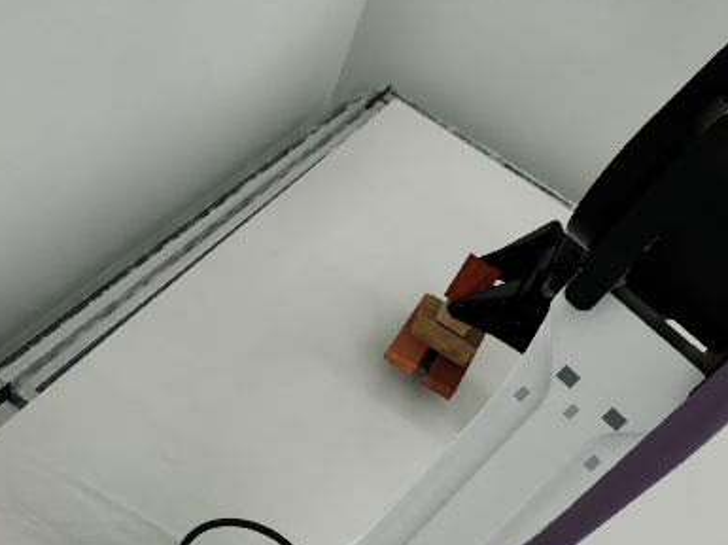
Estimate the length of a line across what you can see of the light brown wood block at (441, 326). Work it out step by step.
Actual size: about 5.8 cm
Edge pixels: (420, 313), (477, 349)
Size in pixels = sqrt((477 - 420)^2 + (349 - 313)^2) = 67 px
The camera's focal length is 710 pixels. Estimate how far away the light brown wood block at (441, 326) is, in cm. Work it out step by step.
Depth = focal length * actual size / size in pixels = 710 * 5.8 / 67 = 61.5 cm
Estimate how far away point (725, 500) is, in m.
0.701
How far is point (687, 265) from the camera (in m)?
0.221
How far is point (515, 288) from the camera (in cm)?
51.2
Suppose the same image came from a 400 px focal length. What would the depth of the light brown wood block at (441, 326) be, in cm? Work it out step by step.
Depth = focal length * actual size / size in pixels = 400 * 5.8 / 67 = 34.6 cm
